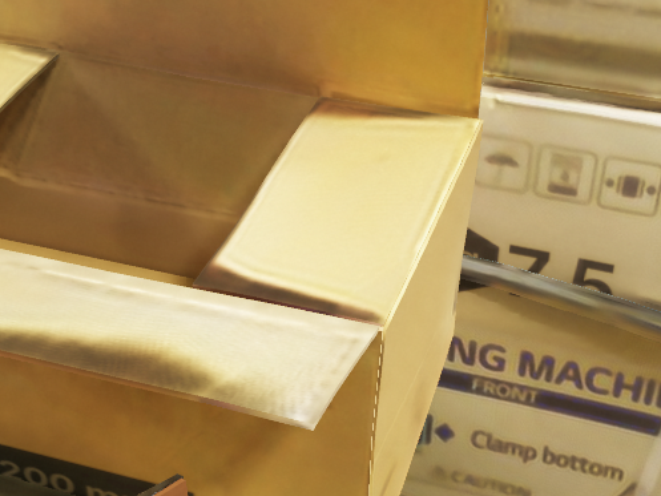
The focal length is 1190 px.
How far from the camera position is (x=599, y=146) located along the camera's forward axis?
3.908 feet

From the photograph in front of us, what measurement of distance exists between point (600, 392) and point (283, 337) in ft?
2.273

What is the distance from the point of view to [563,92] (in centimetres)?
119.7

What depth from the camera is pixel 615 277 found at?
50.09 inches

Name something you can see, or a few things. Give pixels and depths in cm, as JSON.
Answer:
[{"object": "open carton", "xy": [36, 162], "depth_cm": 122.9}]

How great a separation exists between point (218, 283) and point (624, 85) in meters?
0.512

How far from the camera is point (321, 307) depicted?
2.705 ft

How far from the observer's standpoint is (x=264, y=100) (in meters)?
1.098

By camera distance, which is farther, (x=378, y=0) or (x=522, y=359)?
(x=522, y=359)

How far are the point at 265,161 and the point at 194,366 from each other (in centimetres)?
43.6

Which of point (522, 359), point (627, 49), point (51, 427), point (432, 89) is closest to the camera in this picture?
point (51, 427)

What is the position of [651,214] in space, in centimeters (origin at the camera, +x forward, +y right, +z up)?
(121.3, 32.5, 3.4)

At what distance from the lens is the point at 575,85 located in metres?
1.171

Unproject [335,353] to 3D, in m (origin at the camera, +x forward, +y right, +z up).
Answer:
(0.765, 0.003, -0.067)

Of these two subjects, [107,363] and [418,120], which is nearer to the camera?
[107,363]

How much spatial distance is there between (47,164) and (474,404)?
58.2 cm

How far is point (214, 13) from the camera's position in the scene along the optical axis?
106.1 cm

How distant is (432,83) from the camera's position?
40.74 inches
